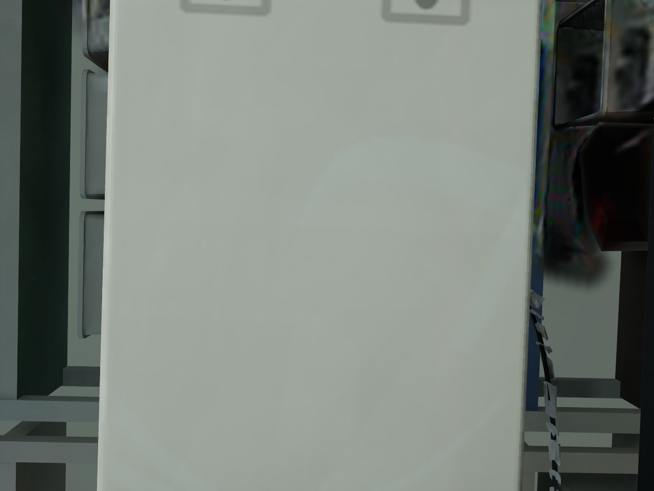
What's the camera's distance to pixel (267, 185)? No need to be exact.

roughly 11 cm

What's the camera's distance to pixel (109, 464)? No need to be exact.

roughly 11 cm

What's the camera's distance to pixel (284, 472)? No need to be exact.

roughly 11 cm

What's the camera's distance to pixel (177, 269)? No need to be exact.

roughly 11 cm

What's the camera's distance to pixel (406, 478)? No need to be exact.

roughly 11 cm

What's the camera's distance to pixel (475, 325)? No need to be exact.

roughly 11 cm

